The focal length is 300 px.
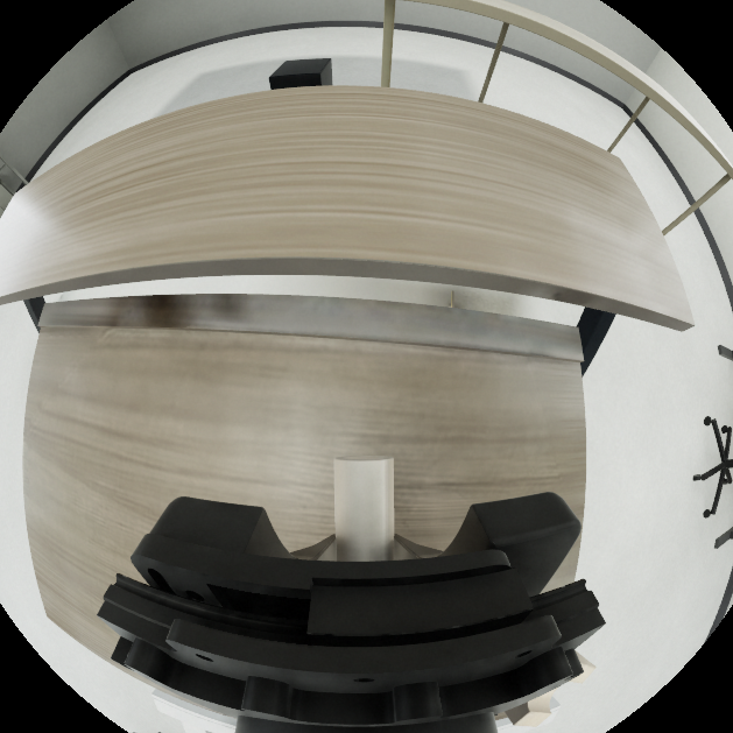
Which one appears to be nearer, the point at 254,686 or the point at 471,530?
the point at 254,686

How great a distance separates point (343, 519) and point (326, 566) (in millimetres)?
101

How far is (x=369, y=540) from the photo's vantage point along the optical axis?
0.393 ft

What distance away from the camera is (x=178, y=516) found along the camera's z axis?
0.040 metres

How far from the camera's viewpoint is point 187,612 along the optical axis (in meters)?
0.029

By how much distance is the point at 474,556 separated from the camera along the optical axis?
1.37 inches

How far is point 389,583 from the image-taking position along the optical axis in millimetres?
33

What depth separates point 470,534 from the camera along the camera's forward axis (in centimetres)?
4.6

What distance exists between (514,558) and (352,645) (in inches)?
1.18

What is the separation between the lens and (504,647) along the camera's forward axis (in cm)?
2.1

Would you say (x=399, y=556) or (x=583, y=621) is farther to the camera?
(x=399, y=556)

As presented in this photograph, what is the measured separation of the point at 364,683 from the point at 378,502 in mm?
106

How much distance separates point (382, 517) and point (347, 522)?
0.016m

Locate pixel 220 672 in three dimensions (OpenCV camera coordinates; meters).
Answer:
(-0.021, 0.045, 0.023)

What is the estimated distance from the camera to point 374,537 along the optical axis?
120mm

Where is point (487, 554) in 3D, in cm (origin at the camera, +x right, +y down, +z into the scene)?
(1.7, 2.7, 3.5)
